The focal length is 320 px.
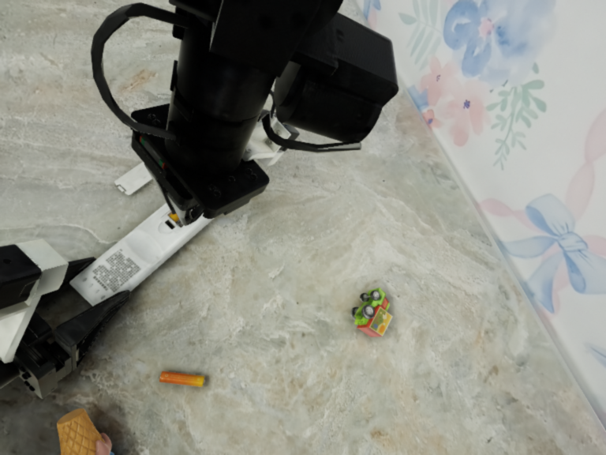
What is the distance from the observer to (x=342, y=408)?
36.3 cm

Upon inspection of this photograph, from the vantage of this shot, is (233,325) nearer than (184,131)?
No

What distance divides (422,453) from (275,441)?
0.170 metres

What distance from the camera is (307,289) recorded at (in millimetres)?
398

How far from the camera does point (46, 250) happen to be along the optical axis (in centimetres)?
23.6

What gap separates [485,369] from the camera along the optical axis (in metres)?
0.419

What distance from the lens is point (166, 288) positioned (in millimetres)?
361

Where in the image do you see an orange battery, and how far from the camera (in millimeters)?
[177,378], 326 millimeters

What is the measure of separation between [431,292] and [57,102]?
0.534 meters

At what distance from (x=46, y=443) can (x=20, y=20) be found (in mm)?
505

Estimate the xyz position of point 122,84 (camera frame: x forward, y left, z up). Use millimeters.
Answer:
(430, 239, 190)

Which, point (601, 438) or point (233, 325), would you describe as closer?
point (233, 325)

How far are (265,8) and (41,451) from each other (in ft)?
1.305

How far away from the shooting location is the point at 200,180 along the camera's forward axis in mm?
243

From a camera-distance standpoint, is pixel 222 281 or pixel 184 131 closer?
pixel 184 131

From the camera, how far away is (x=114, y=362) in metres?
0.327

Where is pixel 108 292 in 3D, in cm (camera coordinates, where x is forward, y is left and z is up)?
(33.1, 19.8, -6.6)

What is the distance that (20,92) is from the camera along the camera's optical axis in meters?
0.395
